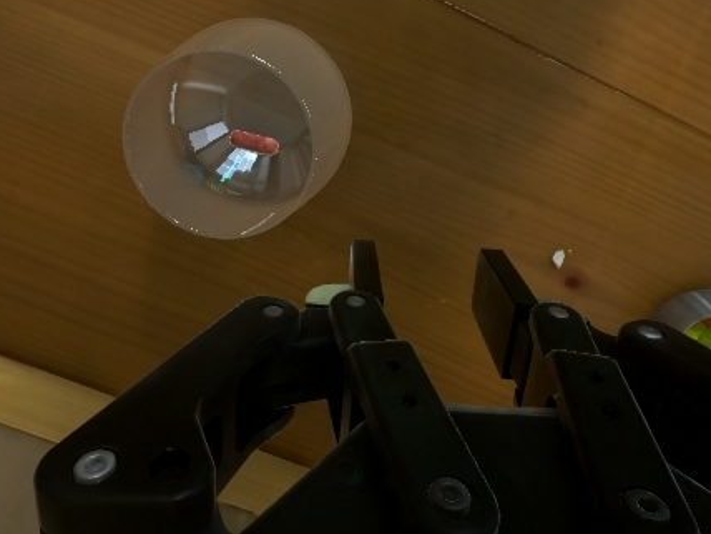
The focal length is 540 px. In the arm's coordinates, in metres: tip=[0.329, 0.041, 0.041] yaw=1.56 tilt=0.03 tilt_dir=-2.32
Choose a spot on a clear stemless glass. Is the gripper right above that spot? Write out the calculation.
Clear stemless glass: at (165, 138)
Spot straight below the gripper: (396, 167)
Offset right in the image ≈ -0.113 m
Offset up in the image ≈ 0.016 m
Image right, in the arm's axes = (cos(yaw), sin(yaw)) = (cos(1.56), sin(1.56)) = (0.011, 1.000)
Image up, in the arm's axes = (-sin(yaw), cos(yaw)) = (-1.000, 0.011)
Move = offset right · image right + offset up · image up = -0.113 · (0.011, 1.000) + 0.016 · (-1.000, 0.011) = (-0.017, -0.113) m
New position = tip + move = (0.329, 0.041) + (-0.017, -0.113) = (0.312, -0.072) m
Distance to move = √((-0.017)² + (-0.113)²) = 0.114 m
Lined up (within 0.02 m)? 0.114 ≥ 0.02, so no
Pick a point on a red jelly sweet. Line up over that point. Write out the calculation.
Red jelly sweet: at (241, 138)
Spot straight below the gripper: (396, 167)
Offset right in the image ≈ -0.083 m
Offset up in the image ≈ 0.014 m
Image right, in the arm's axes = (cos(yaw), sin(yaw)) = (cos(1.56), sin(1.56)) = (0.011, 1.000)
Image up, in the arm's axes = (-sin(yaw), cos(yaw)) = (-1.000, 0.011)
Move = offset right · image right + offset up · image up = -0.083 · (0.011, 1.000) + 0.014 · (-1.000, 0.011) = (-0.015, -0.083) m
New position = tip + move = (0.329, 0.041) + (-0.015, -0.083) = (0.314, -0.042) m
Distance to move = √((-0.015)² + (-0.083)²) = 0.084 m
Lined up to begin with (within 0.02 m)? 0.084 ≥ 0.02, so no
